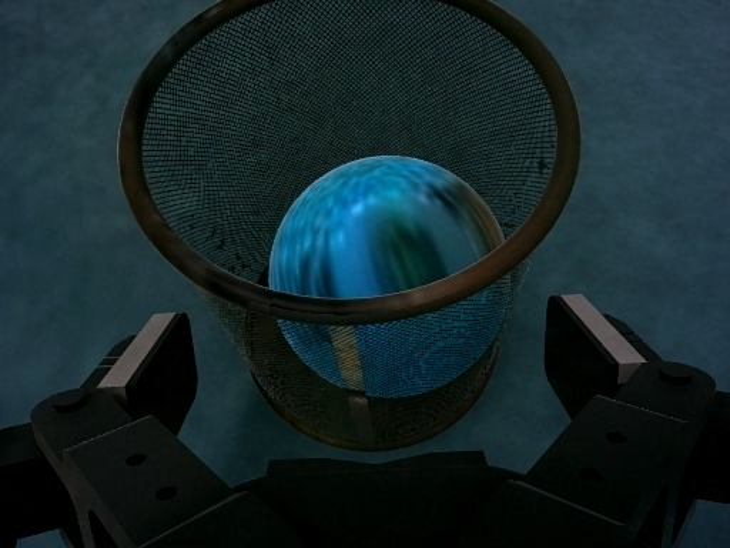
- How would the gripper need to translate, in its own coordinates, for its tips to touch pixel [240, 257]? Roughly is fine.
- Left 4 centimetres, up 1 centimetre and forward 4 centimetres
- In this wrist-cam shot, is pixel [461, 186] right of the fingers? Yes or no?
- Yes
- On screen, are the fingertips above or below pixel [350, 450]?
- Above
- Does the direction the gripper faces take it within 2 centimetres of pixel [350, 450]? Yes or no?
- No
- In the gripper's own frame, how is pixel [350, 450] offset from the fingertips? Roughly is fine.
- Left 1 centimetre, down 5 centimetres, forward 1 centimetre
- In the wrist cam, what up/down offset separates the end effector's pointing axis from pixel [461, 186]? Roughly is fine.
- Up 3 centimetres
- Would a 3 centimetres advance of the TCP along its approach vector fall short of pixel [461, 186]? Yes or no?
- No
